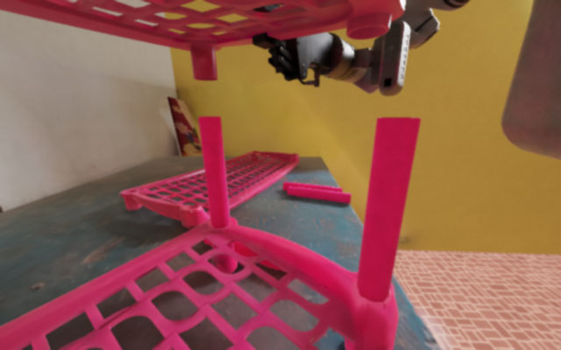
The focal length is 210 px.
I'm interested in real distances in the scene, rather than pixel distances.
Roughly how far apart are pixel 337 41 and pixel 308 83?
0.070m

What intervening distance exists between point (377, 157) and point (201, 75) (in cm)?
23.0

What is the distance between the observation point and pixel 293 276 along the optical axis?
0.718ft

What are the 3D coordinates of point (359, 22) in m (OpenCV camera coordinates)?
(0.055, -0.106, 0.143)

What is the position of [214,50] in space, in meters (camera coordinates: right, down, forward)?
(-0.083, -0.157, 0.259)

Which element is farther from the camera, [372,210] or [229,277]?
[229,277]

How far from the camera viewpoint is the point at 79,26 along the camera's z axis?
0.187m

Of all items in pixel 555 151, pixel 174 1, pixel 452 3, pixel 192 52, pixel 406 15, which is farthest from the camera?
pixel 406 15

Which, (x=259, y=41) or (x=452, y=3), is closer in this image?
(x=259, y=41)

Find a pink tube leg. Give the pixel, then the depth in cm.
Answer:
[211, 152], 24.8 cm

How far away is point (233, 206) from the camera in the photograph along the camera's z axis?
0.496 metres

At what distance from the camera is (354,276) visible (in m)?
0.194

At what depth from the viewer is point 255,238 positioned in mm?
259

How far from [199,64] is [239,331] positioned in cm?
28.4

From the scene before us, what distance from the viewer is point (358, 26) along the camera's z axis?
0.144 m

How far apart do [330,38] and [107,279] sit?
15.45 inches

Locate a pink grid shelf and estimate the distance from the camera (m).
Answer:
[357, 330], 0.175 m

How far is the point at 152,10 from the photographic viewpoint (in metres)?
0.158

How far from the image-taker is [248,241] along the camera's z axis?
0.857 feet
